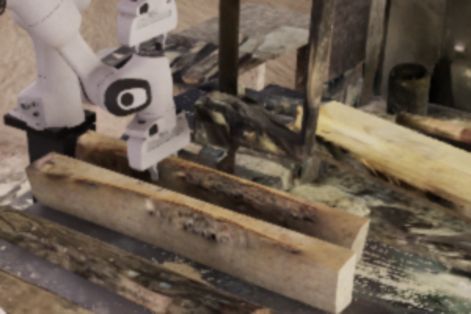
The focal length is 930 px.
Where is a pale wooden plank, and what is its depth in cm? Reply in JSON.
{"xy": [272, 247], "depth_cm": 186.4}
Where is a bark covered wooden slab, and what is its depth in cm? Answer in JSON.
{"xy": [74, 250], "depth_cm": 197.6}
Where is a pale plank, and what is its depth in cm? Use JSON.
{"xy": [457, 184], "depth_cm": 211.9}
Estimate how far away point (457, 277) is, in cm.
196.3
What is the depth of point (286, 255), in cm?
184.5
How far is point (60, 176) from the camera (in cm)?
213.3
